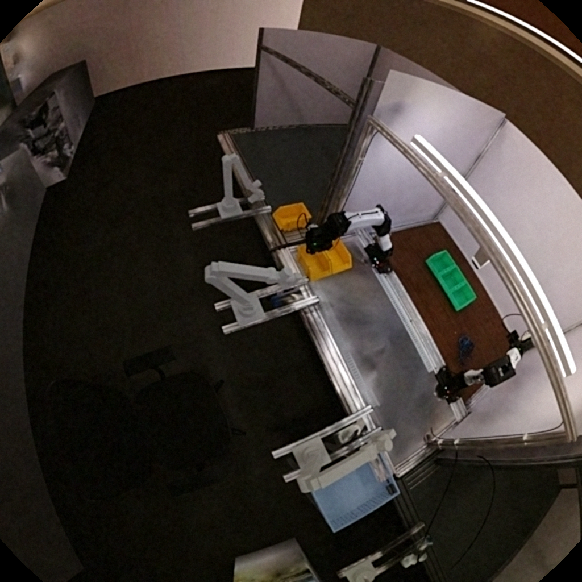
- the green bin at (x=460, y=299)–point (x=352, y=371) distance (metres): 0.89
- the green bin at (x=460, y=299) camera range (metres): 1.41
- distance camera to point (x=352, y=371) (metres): 1.12
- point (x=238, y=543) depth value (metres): 1.17
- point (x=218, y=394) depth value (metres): 1.67
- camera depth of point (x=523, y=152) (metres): 0.95
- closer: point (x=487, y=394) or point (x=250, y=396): point (x=487, y=394)
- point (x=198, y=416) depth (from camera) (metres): 1.16
